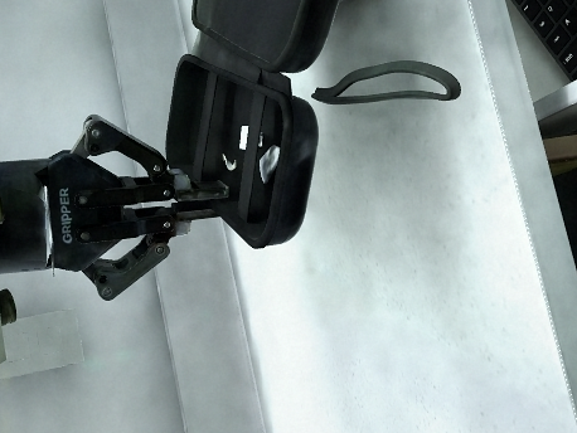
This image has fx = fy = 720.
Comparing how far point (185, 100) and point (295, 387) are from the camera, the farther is point (295, 387).
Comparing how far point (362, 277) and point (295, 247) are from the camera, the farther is point (295, 247).
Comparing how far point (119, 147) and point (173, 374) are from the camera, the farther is point (173, 374).
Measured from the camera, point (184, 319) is 972 millimetres away.
